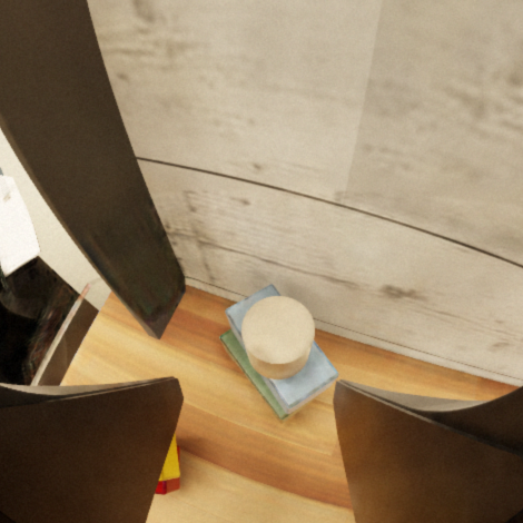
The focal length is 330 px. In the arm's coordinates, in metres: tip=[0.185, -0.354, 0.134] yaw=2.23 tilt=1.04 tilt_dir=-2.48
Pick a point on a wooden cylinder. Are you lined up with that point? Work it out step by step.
Wooden cylinder: pixel (284, 352)
Where the gripper would land, going straight down: (266, 416)
Error right in the image ≈ 0.009 m
Error up in the image ≈ 0.017 m
Image right, in the arm's axes = (cos(yaw), sin(yaw)) = (cos(2.23), sin(2.23)) = (-0.612, 0.790)
Image up, in the arm's axes = (-sin(yaw), cos(yaw)) = (-0.790, -0.612)
Move = error right · image right + error up · image up = 0.009 · (-0.612, 0.790) + 0.017 · (-0.790, -0.612) = (-0.019, -0.003) m
Target = tip + move = (0.185, -0.354) + (-0.019, -0.003) = (0.166, -0.357) m
Distance to move = √((-0.019)² + (-0.003)²) = 0.019 m
Lined up (within 0.02 m)? 0.019 < 0.02, so yes
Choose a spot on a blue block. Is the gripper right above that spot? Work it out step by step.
Blue block: pixel (290, 400)
Where the gripper would land, going straight down: (266, 416)
Error right in the image ≈ 0.013 m
Error up in the image ≈ 0.002 m
Image right, in the arm's axes = (cos(yaw), sin(yaw)) = (cos(2.23), sin(2.23)) = (-0.612, 0.790)
Image up, in the arm's axes = (-sin(yaw), cos(yaw)) = (-0.790, -0.612)
Move = error right · image right + error up · image up = 0.013 · (-0.612, 0.790) + 0.002 · (-0.790, -0.612) = (-0.010, 0.009) m
Target = tip + move = (0.185, -0.354) + (-0.010, 0.009) = (0.175, -0.345) m
Distance to move = √((-0.010)² + 0.009²) = 0.013 m
Lined up (within 0.02 m)? 0.013 < 0.02, so yes
